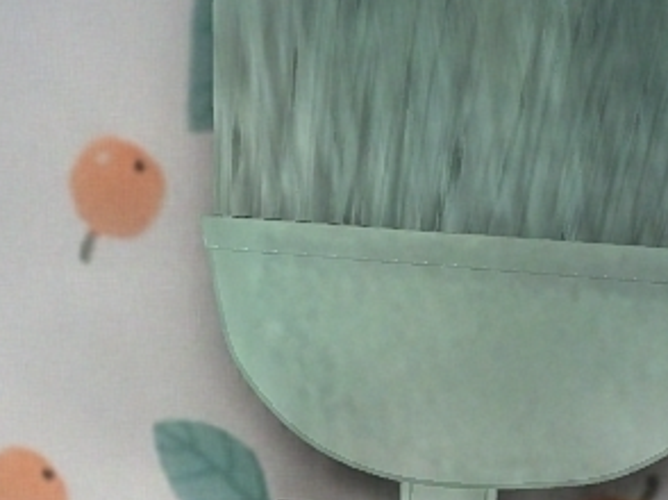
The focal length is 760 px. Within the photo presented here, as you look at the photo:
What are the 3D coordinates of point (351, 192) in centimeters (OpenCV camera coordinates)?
(0.4, -1.1, 15.5)

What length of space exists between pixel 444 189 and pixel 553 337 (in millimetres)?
36

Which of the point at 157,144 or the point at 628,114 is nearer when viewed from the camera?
the point at 628,114

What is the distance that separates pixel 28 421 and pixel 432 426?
95 mm

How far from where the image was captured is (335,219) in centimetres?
15.6

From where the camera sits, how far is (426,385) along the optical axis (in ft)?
0.493

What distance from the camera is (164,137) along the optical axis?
0.172 metres

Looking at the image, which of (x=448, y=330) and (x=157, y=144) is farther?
(x=157, y=144)

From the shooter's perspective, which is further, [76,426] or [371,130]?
[76,426]

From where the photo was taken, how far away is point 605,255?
0.464 ft

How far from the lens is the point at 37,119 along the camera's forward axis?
0.588 feet

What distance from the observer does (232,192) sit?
0.160m

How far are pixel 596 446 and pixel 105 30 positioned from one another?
0.134 metres

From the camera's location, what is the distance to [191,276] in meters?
0.172

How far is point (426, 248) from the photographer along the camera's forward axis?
0.490 feet

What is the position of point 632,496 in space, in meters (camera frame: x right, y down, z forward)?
(0.062, 0.051, 0.150)

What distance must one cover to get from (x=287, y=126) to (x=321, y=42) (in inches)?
0.69
